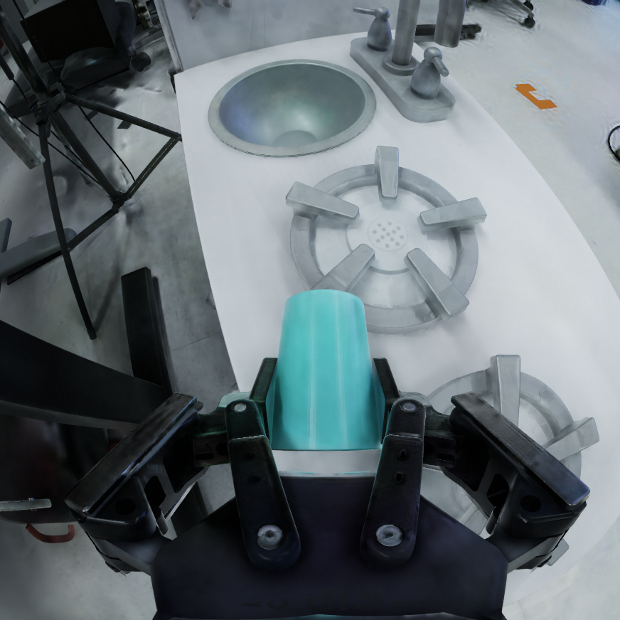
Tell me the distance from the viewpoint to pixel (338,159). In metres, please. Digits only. 0.270
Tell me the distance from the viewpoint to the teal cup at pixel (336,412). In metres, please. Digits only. 0.130
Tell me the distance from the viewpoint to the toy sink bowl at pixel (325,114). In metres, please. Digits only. 0.356
